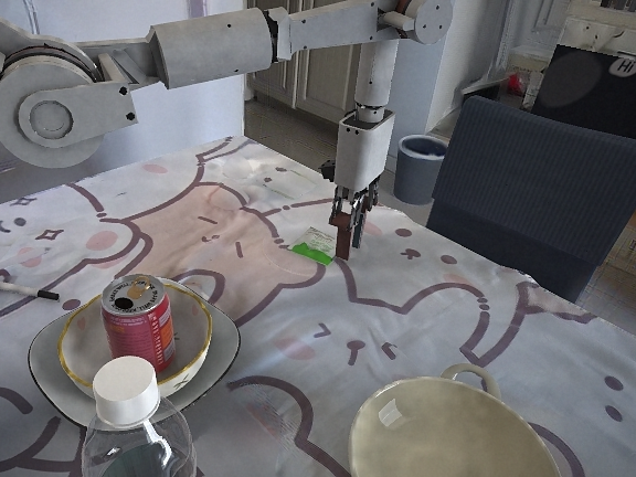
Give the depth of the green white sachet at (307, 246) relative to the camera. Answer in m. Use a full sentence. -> The green white sachet at (307, 246) is at a depth of 0.727 meters.
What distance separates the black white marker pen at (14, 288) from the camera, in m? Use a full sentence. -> The z-distance from the camera to the black white marker pen at (14, 288) is 0.598 meters.
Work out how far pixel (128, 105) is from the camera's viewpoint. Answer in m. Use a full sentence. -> In camera coordinates, pixel (128, 105) has a depth of 0.314 meters.
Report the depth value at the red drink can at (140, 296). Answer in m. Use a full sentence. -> From the viewpoint of this photo, the red drink can at (140, 296) is 0.465 meters away.
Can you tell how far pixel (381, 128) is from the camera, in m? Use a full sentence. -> Looking through the camera, pixel (381, 128) is about 0.597 meters away.
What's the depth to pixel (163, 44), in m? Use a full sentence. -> The camera sees pixel (163, 44) at a depth of 0.397 meters.
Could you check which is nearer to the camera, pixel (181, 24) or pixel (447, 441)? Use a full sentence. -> The nearer to the camera, of pixel (181, 24) and pixel (447, 441), is pixel (181, 24).
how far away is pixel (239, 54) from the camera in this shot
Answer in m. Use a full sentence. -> The estimated depth of pixel (239, 54) from the camera is 0.425 meters.
